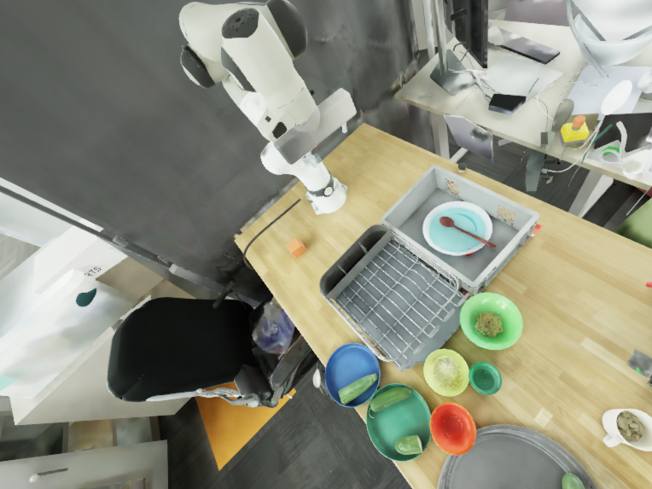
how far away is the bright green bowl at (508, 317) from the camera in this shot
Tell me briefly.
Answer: Roughly 708 millimetres.
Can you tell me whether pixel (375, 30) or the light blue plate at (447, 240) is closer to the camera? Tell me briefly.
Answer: The nearer one is the light blue plate at (447, 240).
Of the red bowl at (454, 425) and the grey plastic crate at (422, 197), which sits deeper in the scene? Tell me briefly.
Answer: My answer is the grey plastic crate.
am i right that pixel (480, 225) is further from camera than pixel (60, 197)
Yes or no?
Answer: No
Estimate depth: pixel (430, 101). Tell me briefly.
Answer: Estimated at 1282 millimetres.
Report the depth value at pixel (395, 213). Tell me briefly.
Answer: 960 millimetres or so.
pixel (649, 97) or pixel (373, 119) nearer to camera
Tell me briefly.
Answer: Pixel (649, 97), I think.
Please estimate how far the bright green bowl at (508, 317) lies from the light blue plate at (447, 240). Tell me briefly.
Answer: Roughly 308 millimetres in a straight line.
